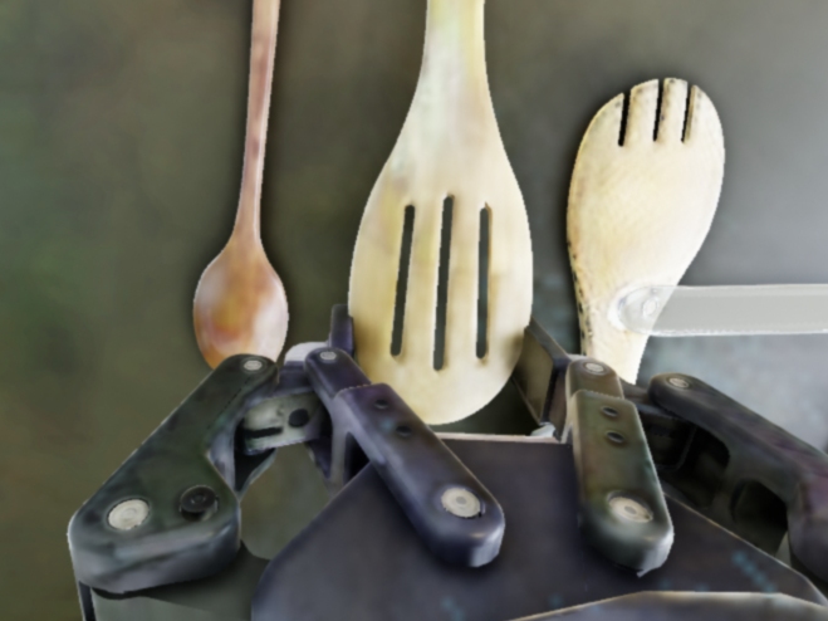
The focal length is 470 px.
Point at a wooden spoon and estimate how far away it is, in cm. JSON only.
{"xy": [246, 304], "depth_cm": 19.8}
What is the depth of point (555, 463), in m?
0.090
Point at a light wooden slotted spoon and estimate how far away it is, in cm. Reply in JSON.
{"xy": [446, 115], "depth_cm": 14.9}
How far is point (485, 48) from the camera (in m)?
0.190
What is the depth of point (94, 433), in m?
0.227
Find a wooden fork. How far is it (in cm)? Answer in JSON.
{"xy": [612, 200], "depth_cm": 19.4}
